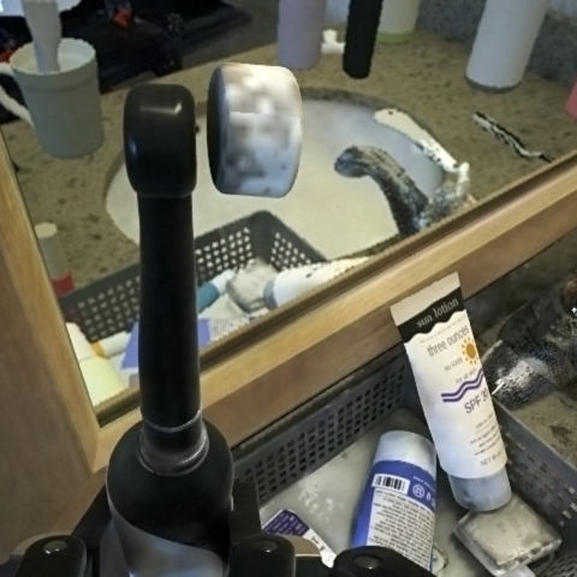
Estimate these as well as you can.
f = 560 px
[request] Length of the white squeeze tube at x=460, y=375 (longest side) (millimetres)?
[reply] Approximately 119 millimetres
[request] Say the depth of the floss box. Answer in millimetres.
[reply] Approximately 338 millimetres
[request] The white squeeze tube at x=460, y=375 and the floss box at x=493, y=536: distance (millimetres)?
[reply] Approximately 99 millimetres
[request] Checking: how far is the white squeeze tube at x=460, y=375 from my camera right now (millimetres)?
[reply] Approximately 339 millimetres
